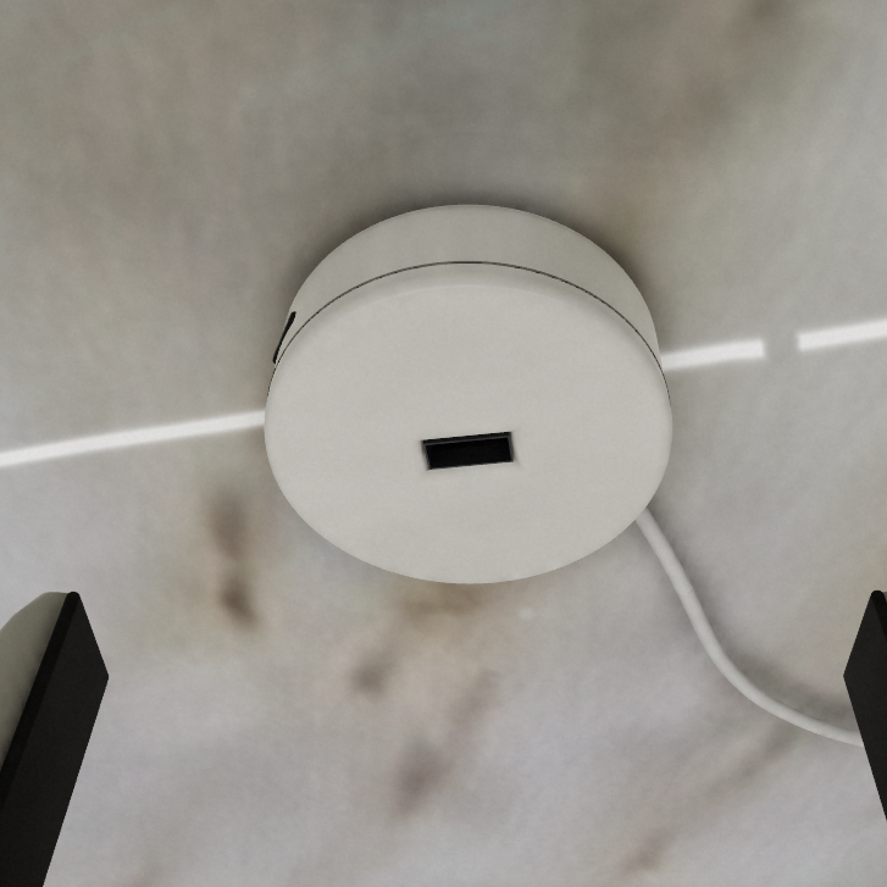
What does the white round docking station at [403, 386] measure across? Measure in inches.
Around 2.2 inches, I'd say.
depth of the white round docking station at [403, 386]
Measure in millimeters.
152 millimeters or so.
